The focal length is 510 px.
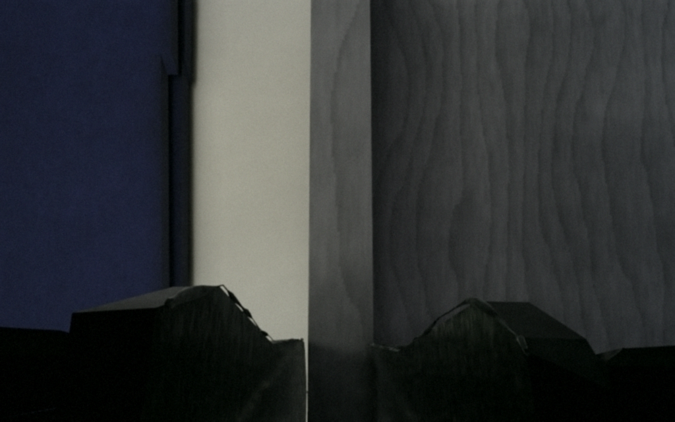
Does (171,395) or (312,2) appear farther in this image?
(312,2)

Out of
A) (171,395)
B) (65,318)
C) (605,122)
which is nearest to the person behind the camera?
(171,395)

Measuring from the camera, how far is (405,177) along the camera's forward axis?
101 mm

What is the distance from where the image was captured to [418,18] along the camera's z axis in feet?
0.347

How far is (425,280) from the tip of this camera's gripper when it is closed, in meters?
0.025

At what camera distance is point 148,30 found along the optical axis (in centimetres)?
14.4

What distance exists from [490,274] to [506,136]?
28mm

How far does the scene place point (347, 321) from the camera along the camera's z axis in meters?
0.062

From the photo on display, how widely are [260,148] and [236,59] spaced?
28 mm

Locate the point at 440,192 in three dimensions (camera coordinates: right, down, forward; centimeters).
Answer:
(2.0, -0.4, 10.0)

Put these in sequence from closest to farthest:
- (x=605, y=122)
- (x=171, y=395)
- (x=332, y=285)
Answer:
1. (x=171, y=395)
2. (x=332, y=285)
3. (x=605, y=122)

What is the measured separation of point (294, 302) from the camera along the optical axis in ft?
0.472

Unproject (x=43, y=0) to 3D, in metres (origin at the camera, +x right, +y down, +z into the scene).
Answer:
(-0.085, -0.061, 0.147)

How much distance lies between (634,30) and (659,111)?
0.059 ft

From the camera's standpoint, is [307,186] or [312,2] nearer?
[312,2]

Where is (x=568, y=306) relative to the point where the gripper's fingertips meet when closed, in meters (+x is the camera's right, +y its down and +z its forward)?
(0.044, -0.001, 0.016)

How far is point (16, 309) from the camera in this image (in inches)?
5.50

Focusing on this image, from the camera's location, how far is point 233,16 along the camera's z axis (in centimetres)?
15.2

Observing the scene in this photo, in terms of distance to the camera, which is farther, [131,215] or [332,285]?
[131,215]

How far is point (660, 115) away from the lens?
0.103 metres

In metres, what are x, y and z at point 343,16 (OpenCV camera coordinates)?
(0.001, -0.026, 0.068)

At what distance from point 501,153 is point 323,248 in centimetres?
5.4

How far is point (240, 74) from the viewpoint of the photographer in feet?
0.494

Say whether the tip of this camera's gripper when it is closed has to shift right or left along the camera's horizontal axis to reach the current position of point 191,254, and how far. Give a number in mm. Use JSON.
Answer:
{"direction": "left", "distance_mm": 43}

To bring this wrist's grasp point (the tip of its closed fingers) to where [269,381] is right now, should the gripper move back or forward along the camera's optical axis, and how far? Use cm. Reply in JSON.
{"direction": "back", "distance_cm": 3.7}

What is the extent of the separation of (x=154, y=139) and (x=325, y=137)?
0.090 meters

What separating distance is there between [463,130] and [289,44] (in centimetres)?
7.0
